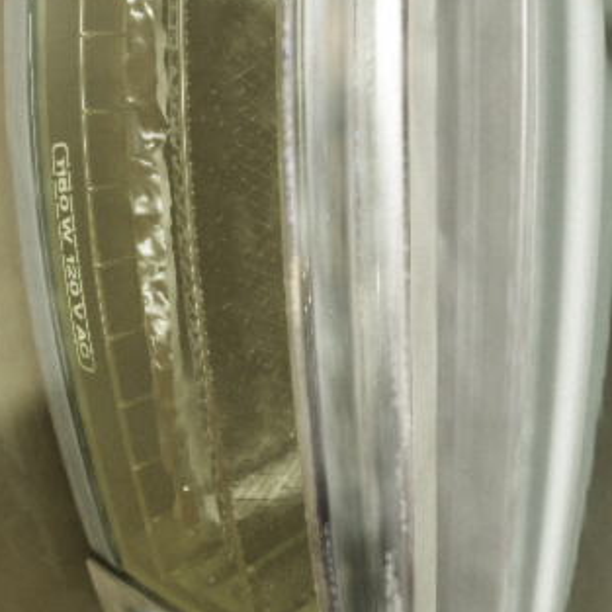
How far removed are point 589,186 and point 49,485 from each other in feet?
1.090

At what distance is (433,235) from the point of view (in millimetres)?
90

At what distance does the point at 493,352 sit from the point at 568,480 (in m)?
0.051

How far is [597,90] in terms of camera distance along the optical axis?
4.93 inches

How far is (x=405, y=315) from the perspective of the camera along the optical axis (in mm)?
86

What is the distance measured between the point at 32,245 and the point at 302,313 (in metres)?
0.218

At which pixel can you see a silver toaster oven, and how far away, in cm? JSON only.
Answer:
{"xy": [352, 16], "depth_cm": 7.7}

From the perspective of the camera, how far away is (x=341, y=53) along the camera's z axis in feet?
0.259

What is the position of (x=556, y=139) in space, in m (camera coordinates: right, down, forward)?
(0.053, -0.036, 0.123)

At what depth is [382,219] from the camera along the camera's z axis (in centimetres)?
8.2

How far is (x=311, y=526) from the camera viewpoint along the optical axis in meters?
0.108

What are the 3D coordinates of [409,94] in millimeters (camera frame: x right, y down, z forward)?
(13, -28, 79)

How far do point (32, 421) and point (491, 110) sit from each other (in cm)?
30.6

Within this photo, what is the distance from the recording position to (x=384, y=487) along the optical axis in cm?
9.4

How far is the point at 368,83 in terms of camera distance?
7.8 centimetres
